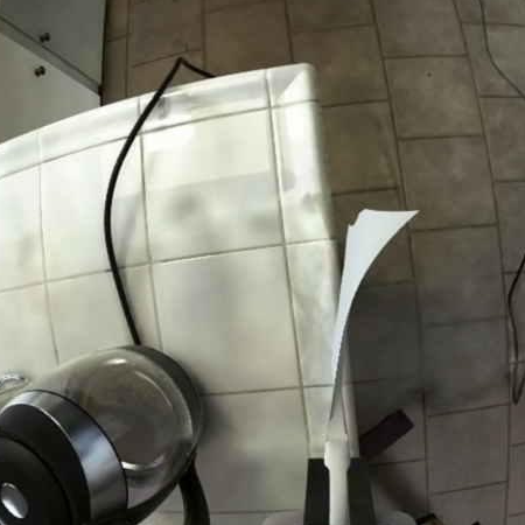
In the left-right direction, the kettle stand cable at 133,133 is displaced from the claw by 8 inches left.
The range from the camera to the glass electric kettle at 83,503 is 10 inches.
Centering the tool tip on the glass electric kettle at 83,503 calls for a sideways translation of 7 inches left.
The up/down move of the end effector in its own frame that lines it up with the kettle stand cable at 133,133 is 7 inches up.
